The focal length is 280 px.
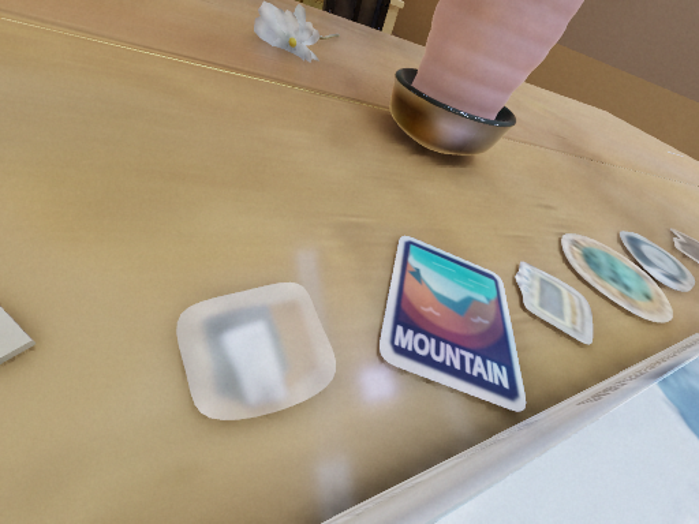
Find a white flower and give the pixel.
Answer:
(268,25)

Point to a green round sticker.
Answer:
[600, 265]

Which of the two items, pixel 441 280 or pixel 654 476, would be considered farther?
pixel 441 280

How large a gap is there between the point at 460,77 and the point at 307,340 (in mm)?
175

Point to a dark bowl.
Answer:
(438, 124)

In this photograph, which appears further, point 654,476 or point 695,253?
point 695,253

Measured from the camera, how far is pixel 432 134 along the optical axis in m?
0.177

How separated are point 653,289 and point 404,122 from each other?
0.177m

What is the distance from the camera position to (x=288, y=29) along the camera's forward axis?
0.831ft

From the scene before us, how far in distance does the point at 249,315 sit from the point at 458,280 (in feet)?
0.267

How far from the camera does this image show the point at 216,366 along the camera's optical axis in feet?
0.218

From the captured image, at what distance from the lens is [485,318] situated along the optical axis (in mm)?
103

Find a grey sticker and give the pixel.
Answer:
(691,250)

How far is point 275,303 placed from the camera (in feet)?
0.269

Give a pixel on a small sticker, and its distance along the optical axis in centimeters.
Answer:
[563, 306], 12.2 centimeters

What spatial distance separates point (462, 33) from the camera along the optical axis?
15.0cm

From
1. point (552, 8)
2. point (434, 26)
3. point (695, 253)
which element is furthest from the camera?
point (695, 253)

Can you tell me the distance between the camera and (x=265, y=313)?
0.079 m

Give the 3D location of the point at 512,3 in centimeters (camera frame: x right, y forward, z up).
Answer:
(8.0, 13.4, 12.6)

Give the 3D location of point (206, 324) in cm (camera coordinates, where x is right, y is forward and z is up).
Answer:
(-3.8, 7.2, -1.6)

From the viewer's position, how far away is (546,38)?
0.479 ft

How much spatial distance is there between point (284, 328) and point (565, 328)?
0.371 feet
